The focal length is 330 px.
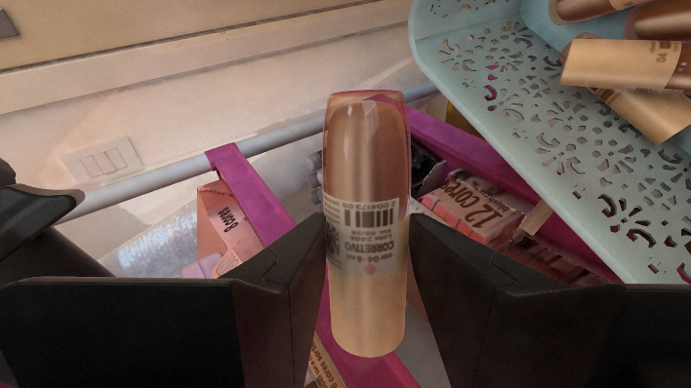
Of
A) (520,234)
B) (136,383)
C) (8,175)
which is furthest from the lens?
(520,234)

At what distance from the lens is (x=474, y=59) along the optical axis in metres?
0.241

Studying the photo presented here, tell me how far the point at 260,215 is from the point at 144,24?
1.647 feet

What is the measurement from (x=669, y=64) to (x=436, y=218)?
26.3 cm

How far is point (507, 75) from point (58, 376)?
270 mm

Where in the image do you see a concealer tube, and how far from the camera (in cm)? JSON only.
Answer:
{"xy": [566, 6], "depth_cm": 21.9}

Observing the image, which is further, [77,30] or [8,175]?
[77,30]

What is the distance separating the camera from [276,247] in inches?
3.00

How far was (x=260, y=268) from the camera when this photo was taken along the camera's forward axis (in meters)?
0.065

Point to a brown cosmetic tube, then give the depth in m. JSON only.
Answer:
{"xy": [651, 18], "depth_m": 0.188}

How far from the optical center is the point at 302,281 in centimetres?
6.9

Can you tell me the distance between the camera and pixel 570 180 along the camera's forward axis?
0.196 meters

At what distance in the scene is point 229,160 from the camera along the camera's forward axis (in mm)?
504

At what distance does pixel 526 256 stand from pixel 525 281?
0.374 m

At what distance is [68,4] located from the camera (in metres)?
0.542

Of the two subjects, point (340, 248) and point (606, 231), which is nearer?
point (340, 248)

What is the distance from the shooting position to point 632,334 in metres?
0.038

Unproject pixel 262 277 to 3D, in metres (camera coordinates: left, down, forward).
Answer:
(0.016, 0.016, 0.061)

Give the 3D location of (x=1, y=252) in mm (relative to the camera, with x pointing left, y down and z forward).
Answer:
(135, 23, 125)
